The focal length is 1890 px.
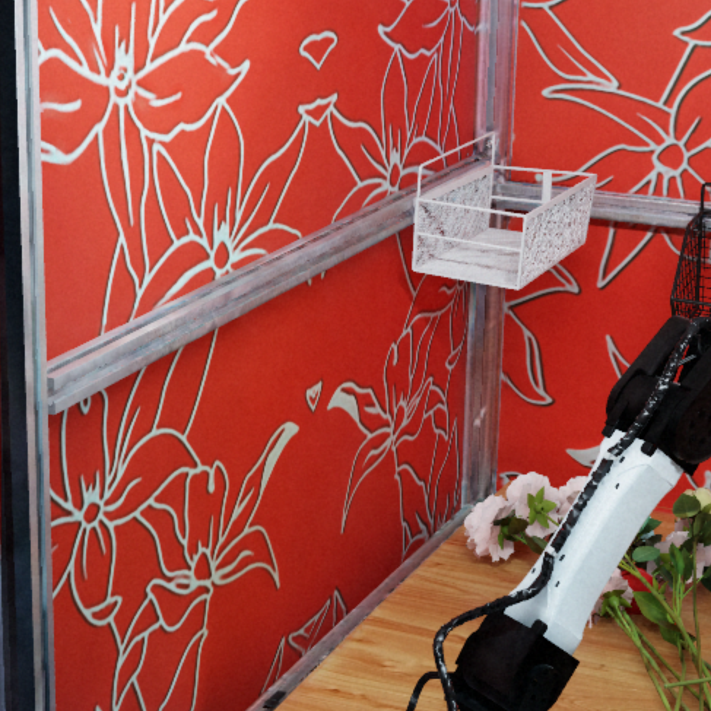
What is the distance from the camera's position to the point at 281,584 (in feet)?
6.494

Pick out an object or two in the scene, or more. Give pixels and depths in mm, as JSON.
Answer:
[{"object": "white mesh basket", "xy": [529, 259], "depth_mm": 2085}]

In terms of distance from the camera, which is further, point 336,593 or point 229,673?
point 336,593

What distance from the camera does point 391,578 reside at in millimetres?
2250

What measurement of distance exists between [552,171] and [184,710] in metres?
0.824

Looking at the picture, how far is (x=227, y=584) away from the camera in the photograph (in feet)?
6.110

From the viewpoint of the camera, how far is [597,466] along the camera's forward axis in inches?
66.03

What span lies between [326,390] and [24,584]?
59.7cm

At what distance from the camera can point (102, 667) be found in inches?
65.48

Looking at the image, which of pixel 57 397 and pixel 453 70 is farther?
pixel 453 70

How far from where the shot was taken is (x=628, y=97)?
2.274m

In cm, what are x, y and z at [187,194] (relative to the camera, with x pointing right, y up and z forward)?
(-15.0, 14.3, 168.2)

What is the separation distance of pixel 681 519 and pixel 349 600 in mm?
402

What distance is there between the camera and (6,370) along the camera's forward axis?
145.1 centimetres

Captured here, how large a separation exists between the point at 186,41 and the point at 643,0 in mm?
781

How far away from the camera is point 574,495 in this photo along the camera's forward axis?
86.47 inches

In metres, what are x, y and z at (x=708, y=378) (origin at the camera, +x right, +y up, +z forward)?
(0.309, -0.020, 1.646)

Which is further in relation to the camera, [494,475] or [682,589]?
[494,475]
